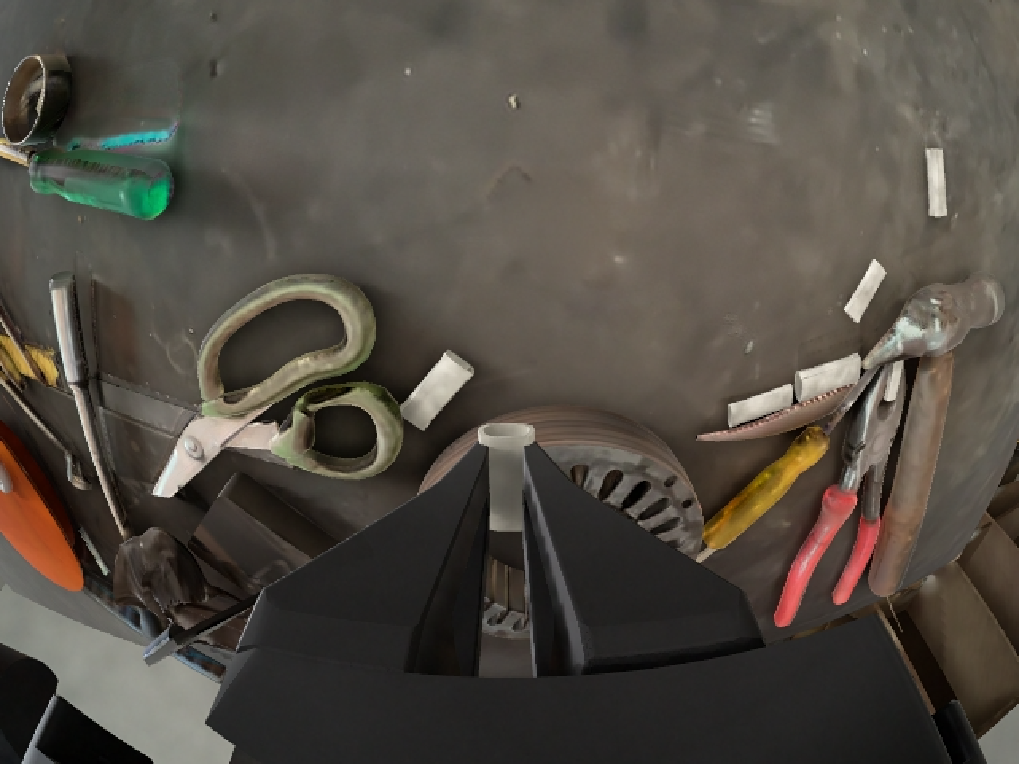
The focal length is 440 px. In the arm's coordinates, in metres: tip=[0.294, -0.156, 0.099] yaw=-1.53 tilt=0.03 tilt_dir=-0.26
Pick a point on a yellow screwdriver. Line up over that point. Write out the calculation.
Yellow screwdriver: pixel (720, 537)
Where the gripper would land: (506, 363)
Gap right in the image ~ 0.105 m
Gap up in the image ~ -0.084 m
Image right, in the arm's axes = (cos(yaw), sin(yaw)) = (cos(-1.53), sin(-1.53)) = (0.041, -0.999)
Image up, in the arm's axes = (-sin(yaw), cos(yaw)) = (0.999, 0.041)
Move = gap right * image right + gap up * image up = 0.105 * (0.041, -0.999) + (-0.084) * (0.999, 0.041) = (-0.080, -0.108) m
New position = tip + move = (0.294, -0.156) + (-0.080, -0.108) = (0.214, -0.264) m
Length of the move = sqrt((-0.080)**2 + (-0.108)**2) = 0.134 m
Already lined up (within 0.02 m)? 0.134 >= 0.02, so no
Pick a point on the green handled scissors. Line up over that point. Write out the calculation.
Green handled scissors: pixel (191, 448)
Where the gripper would land: (506, 363)
Gap right in the image ~ -0.155 m
Gap up in the image ~ -0.041 m
Image right, in the arm's axes = (cos(yaw), sin(yaw)) = (cos(-1.53), sin(-1.53)) = (0.041, -0.999)
Image up, in the arm's axes = (-sin(yaw), cos(yaw)) = (0.999, 0.041)
Move = gap right * image right + gap up * image up = -0.155 * (0.041, -0.999) + (-0.041) * (0.999, 0.041) = (-0.047, 0.153) m
New position = tip + move = (0.294, -0.156) + (-0.047, 0.153) = (0.247, -0.003) m
Length of the move = sqrt((-0.047)**2 + 0.153**2) = 0.160 m
Already lined up (within 0.02 m)? 0.160 >= 0.02, so no
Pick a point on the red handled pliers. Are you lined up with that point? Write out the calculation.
Red handled pliers: pixel (879, 427)
Where the gripper would land: (506, 363)
Gap right in the image ~ 0.192 m
Gap up in the image ~ -0.028 m
Image right, in the arm's axes = (cos(yaw), sin(yaw)) = (cos(-1.53), sin(-1.53)) = (0.041, -0.999)
Image up, in the arm's axes = (-sin(yaw), cos(yaw)) = (0.999, 0.041)
Move = gap right * image right + gap up * image up = 0.192 * (0.041, -0.999) + (-0.028) * (0.999, 0.041) = (-0.020, -0.193) m
New position = tip + move = (0.294, -0.156) + (-0.020, -0.193) = (0.274, -0.349) m
Length of the move = sqrt((-0.020)**2 + (-0.193)**2) = 0.194 m
Lined up (within 0.02 m)? 0.194 >= 0.02, so no
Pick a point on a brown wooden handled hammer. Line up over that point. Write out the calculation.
Brown wooden handled hammer: pixel (981, 295)
Where the gripper would land: (506, 363)
Gap right in the image ~ 0.232 m
Gap up in the image ~ 0.052 m
Image right, in the arm's axes = (cos(yaw), sin(yaw)) = (cos(-1.53), sin(-1.53)) = (0.041, -0.999)
Image up, in the arm's axes = (-sin(yaw), cos(yaw)) = (0.999, 0.041)
Move = gap right * image right + gap up * image up = 0.232 * (0.041, -0.999) + 0.052 * (0.999, 0.041) = (0.061, -0.230) m
New position = tip + move = (0.294, -0.156) + (0.061, -0.230) = (0.355, -0.386) m
Length of the move = sqrt(0.061**2 + (-0.230)**2) = 0.238 m
Already lined up (within 0.02 m)? 0.238 >= 0.02, so no
